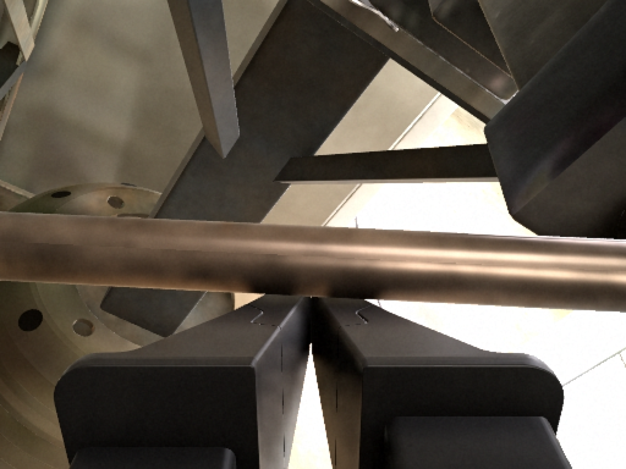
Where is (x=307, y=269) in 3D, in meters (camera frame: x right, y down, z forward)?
(-0.001, 0.007, 0.112)

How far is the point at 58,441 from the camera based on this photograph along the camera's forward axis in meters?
0.780

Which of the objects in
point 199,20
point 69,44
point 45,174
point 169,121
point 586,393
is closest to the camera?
point 199,20

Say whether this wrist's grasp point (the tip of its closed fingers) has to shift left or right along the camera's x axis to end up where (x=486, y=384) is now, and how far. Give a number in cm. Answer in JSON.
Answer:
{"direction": "right", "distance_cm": 2.5}

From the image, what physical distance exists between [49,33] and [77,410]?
3.647 feet

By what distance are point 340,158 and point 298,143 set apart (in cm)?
7.7

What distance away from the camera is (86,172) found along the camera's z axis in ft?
4.058

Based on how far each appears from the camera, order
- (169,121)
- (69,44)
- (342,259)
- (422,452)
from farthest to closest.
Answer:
(169,121), (69,44), (342,259), (422,452)

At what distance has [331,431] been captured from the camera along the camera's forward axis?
0.380 feet

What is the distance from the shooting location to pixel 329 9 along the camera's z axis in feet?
1.105

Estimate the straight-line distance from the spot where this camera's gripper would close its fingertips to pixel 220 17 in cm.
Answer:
35.4

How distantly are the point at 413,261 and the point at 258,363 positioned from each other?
0.041 m

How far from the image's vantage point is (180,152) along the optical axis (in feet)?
3.938

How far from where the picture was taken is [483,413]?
0.274 ft

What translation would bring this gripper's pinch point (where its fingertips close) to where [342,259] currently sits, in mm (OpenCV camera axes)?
(6, -10, -44)

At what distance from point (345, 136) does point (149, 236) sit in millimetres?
1081

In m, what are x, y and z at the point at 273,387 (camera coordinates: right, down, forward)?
(-0.007, 0.025, 0.096)

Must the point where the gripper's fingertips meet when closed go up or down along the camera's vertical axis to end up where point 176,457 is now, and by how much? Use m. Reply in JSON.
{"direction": "down", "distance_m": 0.018}

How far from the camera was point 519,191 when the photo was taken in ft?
0.446

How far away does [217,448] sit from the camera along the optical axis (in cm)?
8.6

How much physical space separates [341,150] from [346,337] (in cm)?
112.0

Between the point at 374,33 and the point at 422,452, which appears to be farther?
the point at 374,33

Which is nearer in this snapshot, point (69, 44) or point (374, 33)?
point (374, 33)

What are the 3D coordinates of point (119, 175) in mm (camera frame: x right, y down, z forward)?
(-415, -127, 1241)

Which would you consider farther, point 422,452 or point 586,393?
point 586,393

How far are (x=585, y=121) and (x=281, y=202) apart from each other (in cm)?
117.0

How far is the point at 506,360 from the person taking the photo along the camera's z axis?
81mm
